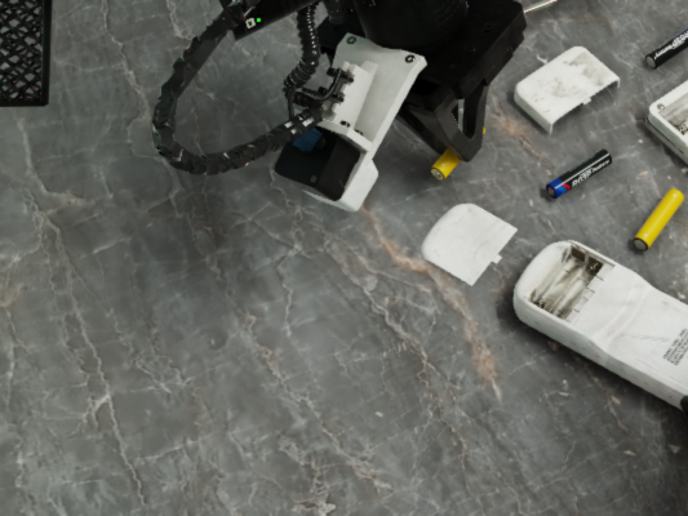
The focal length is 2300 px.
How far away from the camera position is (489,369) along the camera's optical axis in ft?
4.105

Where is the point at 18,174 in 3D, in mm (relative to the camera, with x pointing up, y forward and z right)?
(48, 1331, -188)

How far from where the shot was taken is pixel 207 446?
4.020 ft

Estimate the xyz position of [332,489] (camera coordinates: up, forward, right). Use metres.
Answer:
(-0.122, 1.210, -0.006)

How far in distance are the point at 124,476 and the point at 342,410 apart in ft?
0.399

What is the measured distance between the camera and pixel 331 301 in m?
1.278

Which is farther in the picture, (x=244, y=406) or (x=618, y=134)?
(x=618, y=134)

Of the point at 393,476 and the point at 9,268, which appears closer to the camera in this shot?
the point at 393,476

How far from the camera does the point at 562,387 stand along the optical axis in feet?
4.082

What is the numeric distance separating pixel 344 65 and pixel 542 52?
0.685ft

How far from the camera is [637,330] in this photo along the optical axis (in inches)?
49.04

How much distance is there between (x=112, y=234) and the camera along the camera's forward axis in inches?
51.41

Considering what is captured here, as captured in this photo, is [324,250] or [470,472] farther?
[324,250]

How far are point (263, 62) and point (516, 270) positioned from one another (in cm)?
21.0

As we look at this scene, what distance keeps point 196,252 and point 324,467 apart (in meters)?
0.157

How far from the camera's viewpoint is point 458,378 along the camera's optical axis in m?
1.248

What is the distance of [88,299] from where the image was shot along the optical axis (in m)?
1.280

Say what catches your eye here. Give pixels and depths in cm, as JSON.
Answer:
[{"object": "black battery", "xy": [585, 167], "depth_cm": 131.7}, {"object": "white remote control", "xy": [621, 342], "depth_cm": 124.2}, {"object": "yellow battery", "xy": [448, 164], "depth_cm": 130.3}, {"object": "black wire basket", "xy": [43, 75], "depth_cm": 93.0}]
